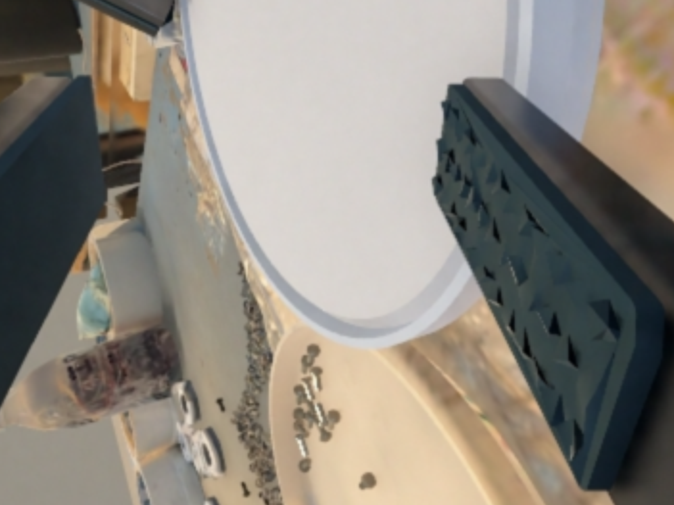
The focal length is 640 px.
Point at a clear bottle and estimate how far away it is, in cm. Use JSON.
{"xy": [125, 386], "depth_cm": 51.7}
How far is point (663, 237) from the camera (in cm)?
5.1
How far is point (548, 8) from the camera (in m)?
0.092
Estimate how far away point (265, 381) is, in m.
0.338
